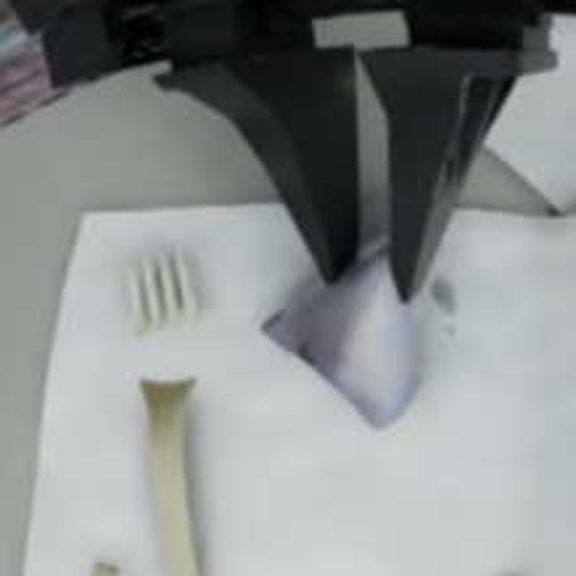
The fork located at <167, 498> lies at roughly 0.155 metres from the camera.
From where the picture was taken, pixel <521, 437> is about 0.152 metres away.
The camera is separated from pixel <40, 490> by 0.174 metres.
Looking through the camera, pixel <75, 72> is about 0.140 metres away.
The distance from the camera to pixel <48, 376> is 0.187 metres.
